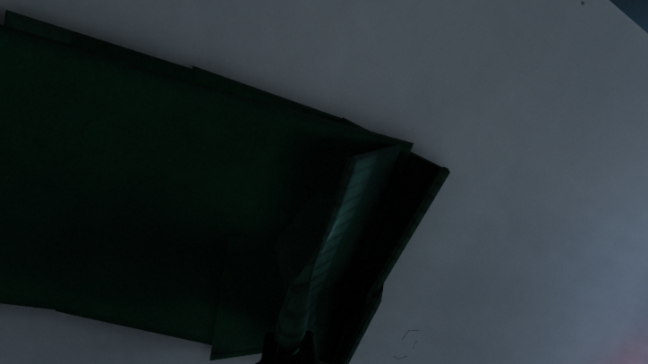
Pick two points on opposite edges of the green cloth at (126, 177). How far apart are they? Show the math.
Real size: about 13.9 cm
Opposite edges: (76, 315), (169, 61)
Size in pixels = sqrt((169 - 76)^2 + (315 - 61)^2) = 270 px
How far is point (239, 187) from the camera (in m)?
0.224
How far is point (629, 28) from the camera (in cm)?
29.0
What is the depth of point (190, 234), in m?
0.226
